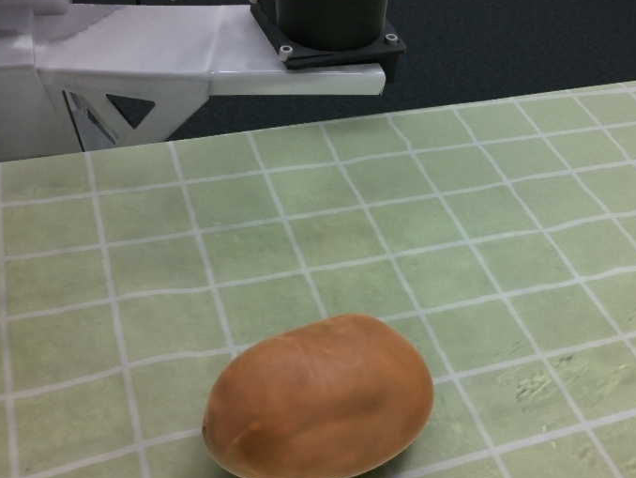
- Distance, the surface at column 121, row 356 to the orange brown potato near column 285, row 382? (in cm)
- Roughly 10.3 cm
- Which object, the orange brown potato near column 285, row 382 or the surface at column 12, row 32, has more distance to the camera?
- The surface at column 12, row 32
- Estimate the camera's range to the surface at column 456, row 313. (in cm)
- Roughly 37.4 cm
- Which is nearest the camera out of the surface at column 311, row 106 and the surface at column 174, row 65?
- The surface at column 174, row 65
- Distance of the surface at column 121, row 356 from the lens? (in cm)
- Roughly 33.4 cm
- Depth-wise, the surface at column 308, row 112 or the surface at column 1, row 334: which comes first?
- The surface at column 1, row 334
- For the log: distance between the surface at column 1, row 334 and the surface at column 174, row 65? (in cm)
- Roughly 22.0 cm
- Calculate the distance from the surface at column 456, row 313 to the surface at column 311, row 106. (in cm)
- Roughly 141.4 cm
